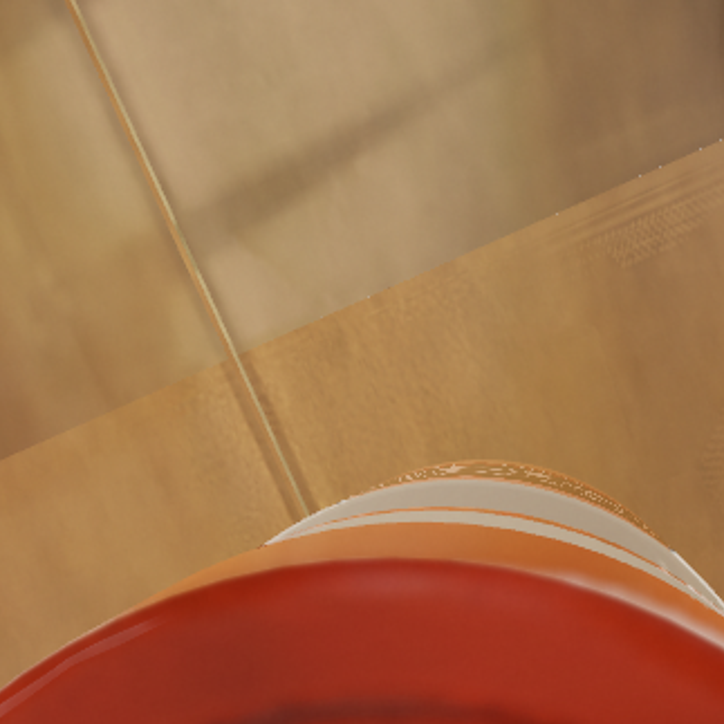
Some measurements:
In this photo, of the spot at pixel (684, 187) and the spot at pixel (137, 662), the more distant one is the spot at pixel (684, 187).
In this photo, of the spot at pixel (61, 270) and the spot at pixel (341, 671), the more distant one is the spot at pixel (61, 270).
In this image, the depth of the spot at pixel (122, 393) is roughly 0.308 meters.
The estimated depth of the spot at pixel (263, 344) from the camera is 0.305 meters.
The image puts the spot at pixel (310, 200) at a depth of 0.303 meters.
The straight-line distance between the spot at pixel (263, 344) and the spot at pixel (61, 270) is 0.038 meters.
The 3D distance between the spot at pixel (310, 200) and the spot at pixel (137, 662) comes to 0.240 meters.
